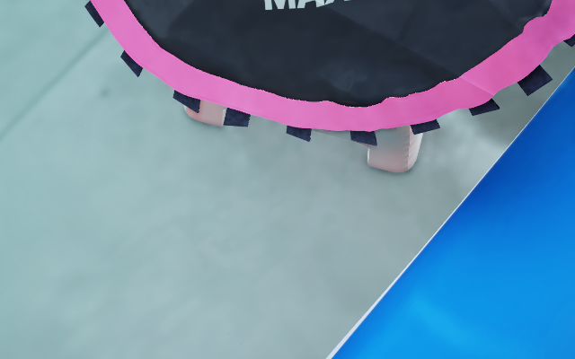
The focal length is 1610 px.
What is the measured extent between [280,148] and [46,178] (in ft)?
1.196

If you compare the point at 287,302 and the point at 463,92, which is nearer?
the point at 463,92

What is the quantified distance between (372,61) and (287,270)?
541 mm

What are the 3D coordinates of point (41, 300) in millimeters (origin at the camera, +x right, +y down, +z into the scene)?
(-374, 184, 2451)

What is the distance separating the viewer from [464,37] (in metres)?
1.982

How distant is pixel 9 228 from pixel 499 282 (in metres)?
0.989

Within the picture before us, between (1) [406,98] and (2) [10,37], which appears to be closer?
(1) [406,98]

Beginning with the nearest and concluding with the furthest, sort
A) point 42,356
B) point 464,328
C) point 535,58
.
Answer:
point 464,328 → point 535,58 → point 42,356

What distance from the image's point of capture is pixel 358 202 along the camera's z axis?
2474mm

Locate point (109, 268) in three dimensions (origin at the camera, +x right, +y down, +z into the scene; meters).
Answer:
(-0.272, 0.136, 2.459)

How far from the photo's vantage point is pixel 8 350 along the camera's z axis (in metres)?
2.438

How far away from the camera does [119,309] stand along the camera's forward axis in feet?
8.031

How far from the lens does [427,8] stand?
198.1 centimetres

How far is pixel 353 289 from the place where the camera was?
2450 mm

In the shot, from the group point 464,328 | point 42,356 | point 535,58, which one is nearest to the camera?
point 464,328

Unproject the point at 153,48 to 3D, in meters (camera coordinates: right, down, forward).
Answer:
(-0.170, -0.166, 2.041)

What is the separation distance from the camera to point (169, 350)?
2436 mm

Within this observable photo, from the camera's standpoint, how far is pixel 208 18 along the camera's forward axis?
2016mm

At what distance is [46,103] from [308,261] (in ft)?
1.565

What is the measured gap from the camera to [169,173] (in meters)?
2.485

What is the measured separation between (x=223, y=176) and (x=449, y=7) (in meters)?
0.622

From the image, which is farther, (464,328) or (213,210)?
(213,210)

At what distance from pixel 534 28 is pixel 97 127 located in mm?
807
